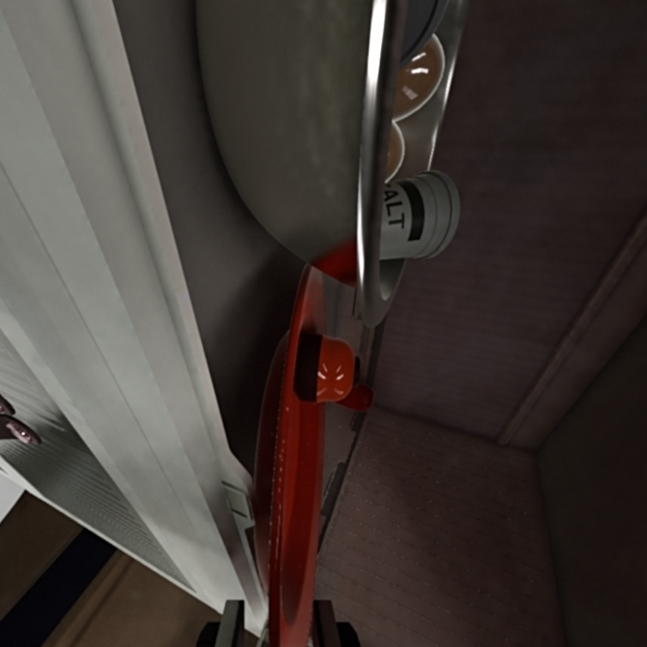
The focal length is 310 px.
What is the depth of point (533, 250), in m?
0.26
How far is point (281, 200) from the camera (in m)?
0.10
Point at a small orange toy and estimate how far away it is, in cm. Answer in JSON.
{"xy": [316, 359], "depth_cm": 21.6}
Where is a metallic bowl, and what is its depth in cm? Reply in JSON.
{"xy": [328, 6], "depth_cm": 6.0}
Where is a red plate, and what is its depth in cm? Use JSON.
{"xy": [290, 438], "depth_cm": 24.9}
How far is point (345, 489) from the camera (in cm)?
35.3
